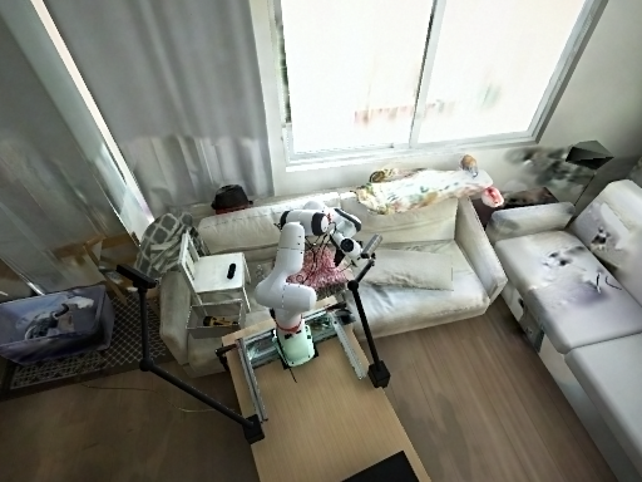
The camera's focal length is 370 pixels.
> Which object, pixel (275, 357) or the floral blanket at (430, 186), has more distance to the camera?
Of pixel (275, 357) and the floral blanket at (430, 186), the one farther from the camera is the floral blanket at (430, 186).
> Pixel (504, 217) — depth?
Pixel (504, 217) is at a depth of 8.4 ft.
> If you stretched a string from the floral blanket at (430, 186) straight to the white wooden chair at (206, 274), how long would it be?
The vector from the floral blanket at (430, 186) to the white wooden chair at (206, 274) has a length of 5.0 ft.
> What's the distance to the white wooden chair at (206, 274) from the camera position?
The white wooden chair at (206, 274) lies at roughly 7.2 ft from the camera.
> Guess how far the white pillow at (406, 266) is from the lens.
The scene depth at the white pillow at (406, 266) is 7.8 ft.
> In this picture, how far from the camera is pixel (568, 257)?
In camera coordinates, pixel (568, 257) has a depth of 8.3 ft.
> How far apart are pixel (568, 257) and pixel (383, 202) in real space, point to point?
The vector from pixel (568, 257) to pixel (383, 202) has a length of 4.4 ft.
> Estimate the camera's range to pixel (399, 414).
The distance from the camera to pixel (399, 414) is 7.5 ft.
